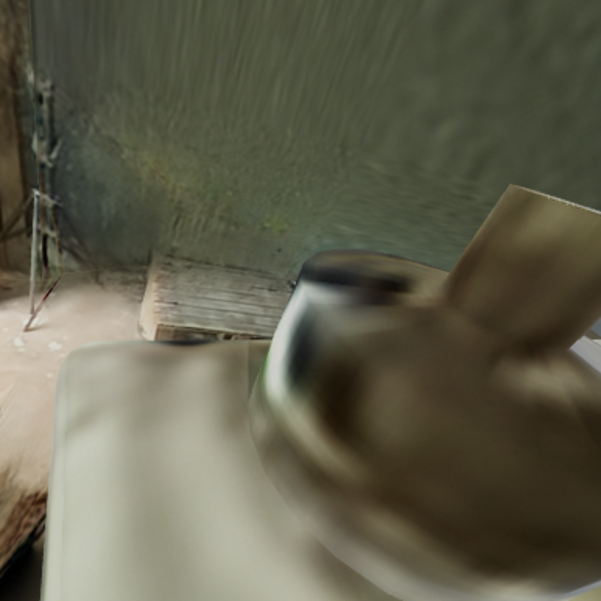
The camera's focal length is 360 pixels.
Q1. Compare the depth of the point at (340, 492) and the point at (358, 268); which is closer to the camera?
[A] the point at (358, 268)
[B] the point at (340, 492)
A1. B

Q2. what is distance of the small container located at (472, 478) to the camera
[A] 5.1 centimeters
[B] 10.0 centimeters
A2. A

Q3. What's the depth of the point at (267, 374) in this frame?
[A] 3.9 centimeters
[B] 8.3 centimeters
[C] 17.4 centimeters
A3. B

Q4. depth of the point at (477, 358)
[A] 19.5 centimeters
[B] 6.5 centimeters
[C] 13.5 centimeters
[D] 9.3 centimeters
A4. B

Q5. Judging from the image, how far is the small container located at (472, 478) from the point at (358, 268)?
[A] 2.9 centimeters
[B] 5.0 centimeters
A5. B

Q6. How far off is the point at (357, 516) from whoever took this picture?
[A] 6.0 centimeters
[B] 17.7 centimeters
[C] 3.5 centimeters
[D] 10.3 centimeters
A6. A

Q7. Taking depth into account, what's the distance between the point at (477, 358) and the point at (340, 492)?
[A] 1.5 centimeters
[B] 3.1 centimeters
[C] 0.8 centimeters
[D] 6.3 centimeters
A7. B

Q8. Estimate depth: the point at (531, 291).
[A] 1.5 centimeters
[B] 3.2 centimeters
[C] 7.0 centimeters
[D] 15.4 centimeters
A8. C

